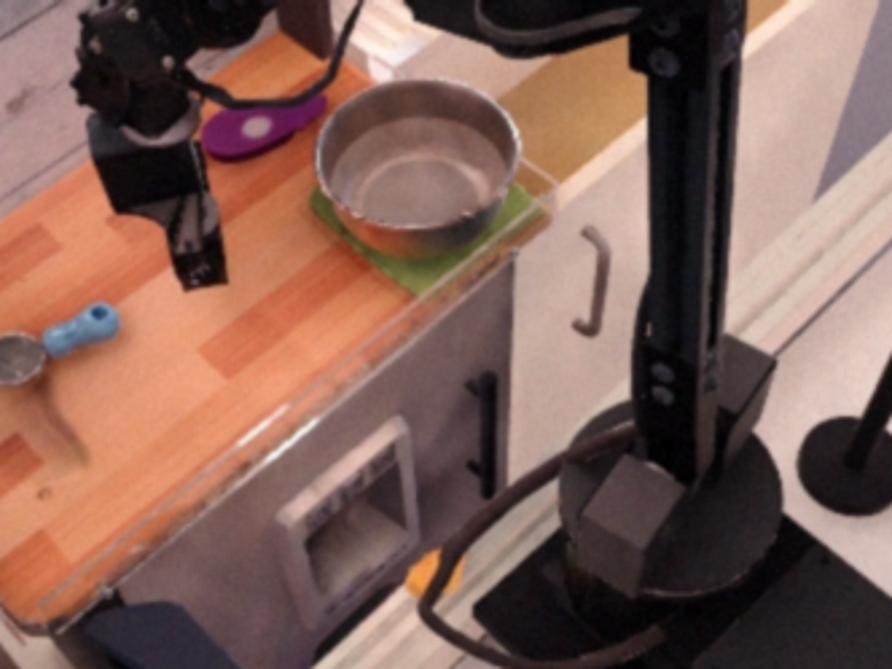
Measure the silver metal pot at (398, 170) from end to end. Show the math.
True size ≈ 12.0 cm
Endpoints: (328, 120), (501, 207)
Size in pixels = sqrt((501 - 328)^2 + (207 - 120)^2) = 194 px
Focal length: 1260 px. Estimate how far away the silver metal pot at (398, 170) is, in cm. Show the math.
Depth = focal length * true size / size in pixels = 1260 * 12.0 / 194 = 77.9 cm
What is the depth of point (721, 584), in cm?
52.8
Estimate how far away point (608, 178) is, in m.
0.90
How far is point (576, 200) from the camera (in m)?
0.88
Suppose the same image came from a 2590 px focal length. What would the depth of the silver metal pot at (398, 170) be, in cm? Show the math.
Depth = focal length * true size / size in pixels = 2590 * 12.0 / 194 = 160.2 cm
